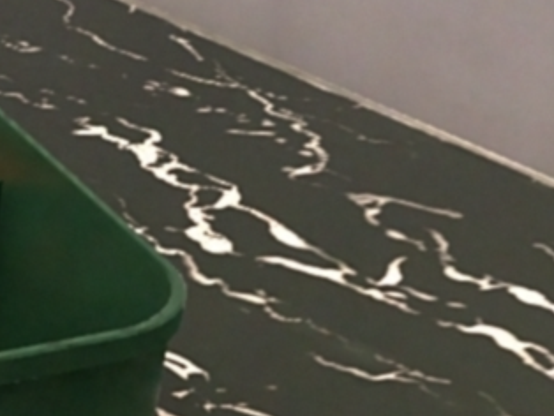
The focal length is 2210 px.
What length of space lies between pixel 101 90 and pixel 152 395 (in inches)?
13.58

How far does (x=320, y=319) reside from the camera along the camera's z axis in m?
0.729

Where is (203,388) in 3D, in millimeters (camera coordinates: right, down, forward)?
(-22, 56, 680)

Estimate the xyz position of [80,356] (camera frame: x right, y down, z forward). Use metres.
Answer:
(-0.047, 0.035, 0.524)

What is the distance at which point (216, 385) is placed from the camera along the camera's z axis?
683 mm

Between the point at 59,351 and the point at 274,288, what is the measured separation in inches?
9.11

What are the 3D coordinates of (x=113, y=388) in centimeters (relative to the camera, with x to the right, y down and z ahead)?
(-4.0, 4.4, 53.8)

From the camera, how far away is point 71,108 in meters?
0.864

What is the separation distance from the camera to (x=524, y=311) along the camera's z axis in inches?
29.58

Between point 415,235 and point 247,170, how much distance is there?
74 millimetres

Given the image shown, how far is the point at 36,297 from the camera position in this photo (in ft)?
2.046

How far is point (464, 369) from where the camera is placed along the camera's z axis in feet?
2.329

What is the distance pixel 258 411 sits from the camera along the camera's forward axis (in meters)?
0.671

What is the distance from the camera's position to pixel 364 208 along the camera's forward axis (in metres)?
0.810

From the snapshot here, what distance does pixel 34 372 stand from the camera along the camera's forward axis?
0.519 m
